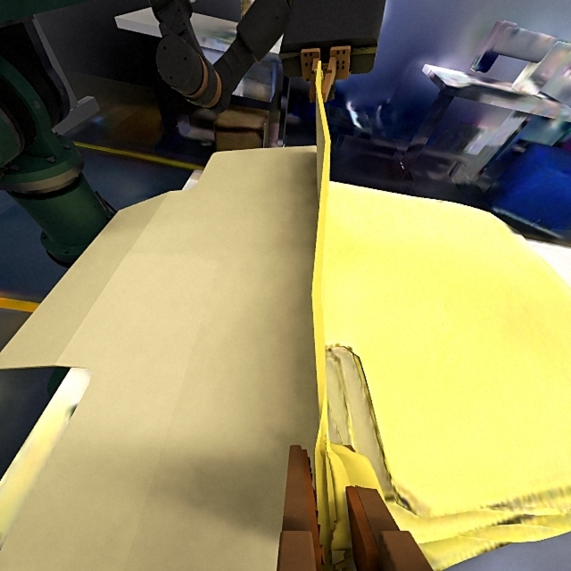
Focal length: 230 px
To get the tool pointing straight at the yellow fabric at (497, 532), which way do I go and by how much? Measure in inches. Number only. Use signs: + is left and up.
(-6.5, -5.3)

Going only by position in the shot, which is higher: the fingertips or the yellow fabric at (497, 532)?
the fingertips

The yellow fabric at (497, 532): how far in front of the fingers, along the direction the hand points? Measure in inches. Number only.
4.5

